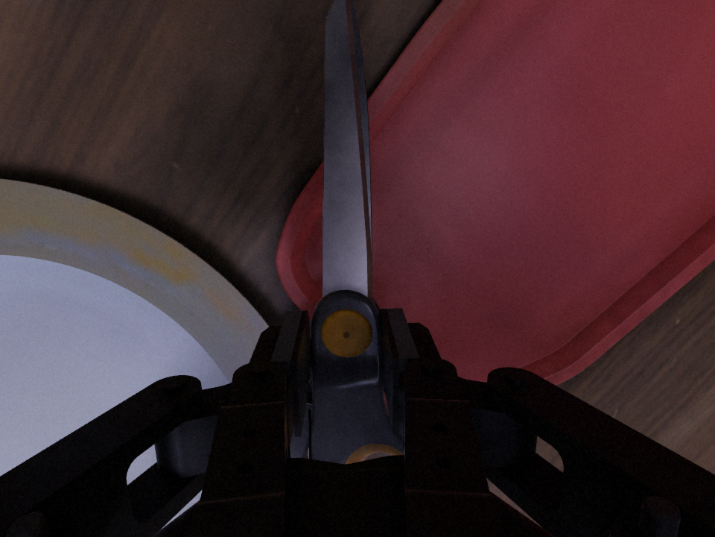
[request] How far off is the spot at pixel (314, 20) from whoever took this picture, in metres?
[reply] 0.178 metres.
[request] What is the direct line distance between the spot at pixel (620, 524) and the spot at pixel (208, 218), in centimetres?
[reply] 16.9 centimetres.
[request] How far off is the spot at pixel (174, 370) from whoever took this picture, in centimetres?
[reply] 21.6 centimetres.
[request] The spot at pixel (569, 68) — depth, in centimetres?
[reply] 18.3 centimetres.
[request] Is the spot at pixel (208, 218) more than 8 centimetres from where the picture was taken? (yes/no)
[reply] Yes.
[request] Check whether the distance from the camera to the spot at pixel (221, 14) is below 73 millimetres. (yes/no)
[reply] No.
